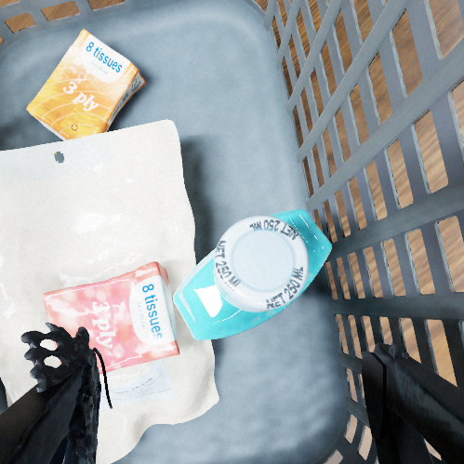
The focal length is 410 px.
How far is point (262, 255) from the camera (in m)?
0.132
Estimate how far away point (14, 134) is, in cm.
33.0
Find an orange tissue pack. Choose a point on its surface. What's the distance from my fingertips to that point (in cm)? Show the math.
Where the fingertips would meet: pixel (230, 370), depth ~ 10.4 cm
Orange tissue pack: pixel (95, 78), depth ~ 30.6 cm
Forward = object depth - fingertip depth = 30.6 - 10.4 = 20.2 cm
Right of the fingertips ~ -8.7 cm
Down from the fingertips ~ -17.1 cm
Straight-line distance = sqrt(forward**2 + right**2 + down**2) = sqrt(20.2**2 + (-8.7)**2 + (-17.1)**2) = 27.9 cm
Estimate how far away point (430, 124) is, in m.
0.326
